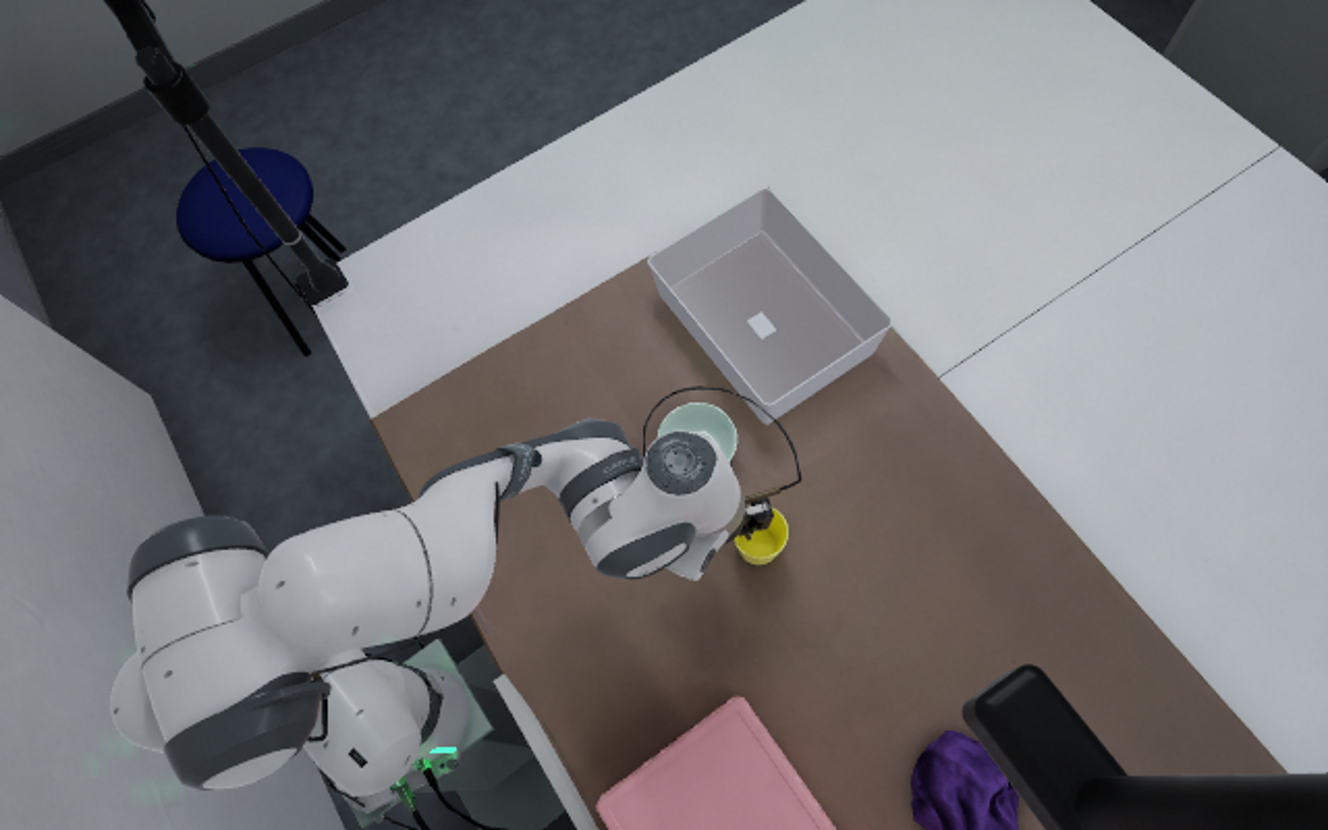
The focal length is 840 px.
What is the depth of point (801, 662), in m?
1.164
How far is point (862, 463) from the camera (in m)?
1.274
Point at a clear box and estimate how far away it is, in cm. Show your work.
Position in the image: (754, 316)
Endpoints: (707, 222), (834, 379)
Apparent span = sqrt((834 - 707)^2 + (379 - 222)^2) = 202 px
Physical span: about 33.0 cm
Distance = focal length * physical span / apparent span = 840 * 33.0 / 202 = 137.2 cm
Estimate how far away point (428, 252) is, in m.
1.488
